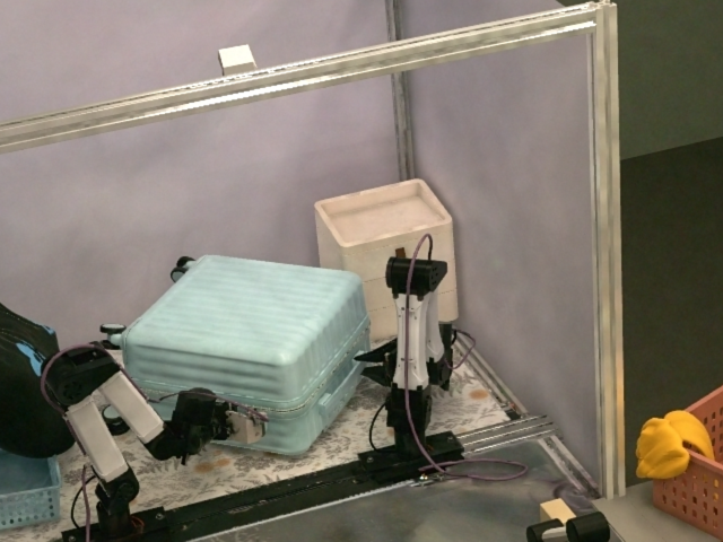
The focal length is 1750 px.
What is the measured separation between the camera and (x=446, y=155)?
3.919 metres

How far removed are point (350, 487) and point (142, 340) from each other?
1.735 ft

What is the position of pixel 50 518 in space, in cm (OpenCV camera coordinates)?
(-61.6, 49.1, 346.4)

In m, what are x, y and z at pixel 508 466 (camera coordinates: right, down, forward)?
(0.294, 0.391, 3.504)

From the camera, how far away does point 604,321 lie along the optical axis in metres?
3.196

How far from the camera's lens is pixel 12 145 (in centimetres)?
268.3

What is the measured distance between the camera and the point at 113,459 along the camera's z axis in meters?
3.294

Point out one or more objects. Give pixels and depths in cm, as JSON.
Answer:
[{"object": "yellow garment", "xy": [668, 454], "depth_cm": 320.9}]

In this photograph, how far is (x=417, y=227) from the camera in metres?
3.932

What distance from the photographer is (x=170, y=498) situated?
3508 millimetres

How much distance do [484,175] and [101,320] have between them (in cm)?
99.8

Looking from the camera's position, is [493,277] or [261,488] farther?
[493,277]

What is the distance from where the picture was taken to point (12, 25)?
12.247 ft

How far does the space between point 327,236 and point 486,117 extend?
537 mm

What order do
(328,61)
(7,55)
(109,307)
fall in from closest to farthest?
(328,61) < (7,55) < (109,307)

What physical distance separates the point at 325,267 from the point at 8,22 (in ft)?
2.965

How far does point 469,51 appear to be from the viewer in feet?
9.435

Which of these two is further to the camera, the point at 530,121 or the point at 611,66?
the point at 530,121
